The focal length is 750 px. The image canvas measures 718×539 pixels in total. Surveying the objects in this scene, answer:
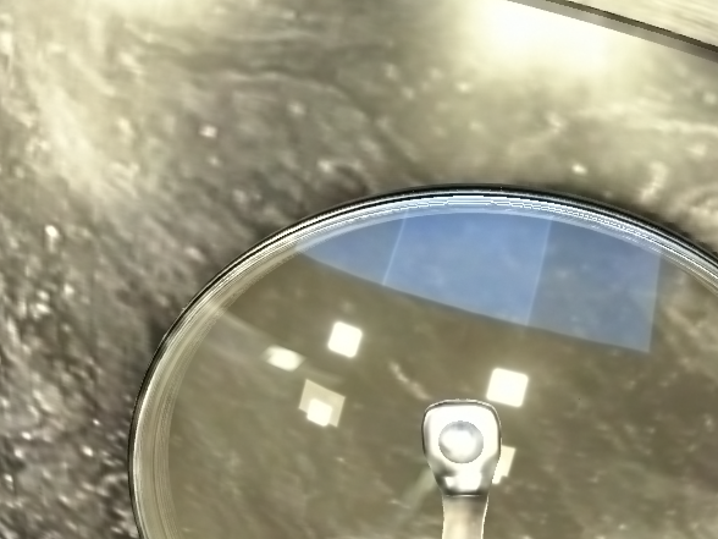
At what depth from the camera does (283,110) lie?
0.476 feet

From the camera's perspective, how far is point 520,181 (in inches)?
5.51

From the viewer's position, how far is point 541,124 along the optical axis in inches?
5.34

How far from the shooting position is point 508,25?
0.131 m

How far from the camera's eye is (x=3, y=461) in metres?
0.195

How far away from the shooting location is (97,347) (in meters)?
0.174

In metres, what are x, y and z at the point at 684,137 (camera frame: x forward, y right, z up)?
(0.130, 0.060, 0.025)

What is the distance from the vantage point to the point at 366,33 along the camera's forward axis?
0.137 m

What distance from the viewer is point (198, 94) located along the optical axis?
0.484 ft

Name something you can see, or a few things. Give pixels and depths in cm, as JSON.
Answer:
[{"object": "glass lid", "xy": [430, 532], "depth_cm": 13.8}]
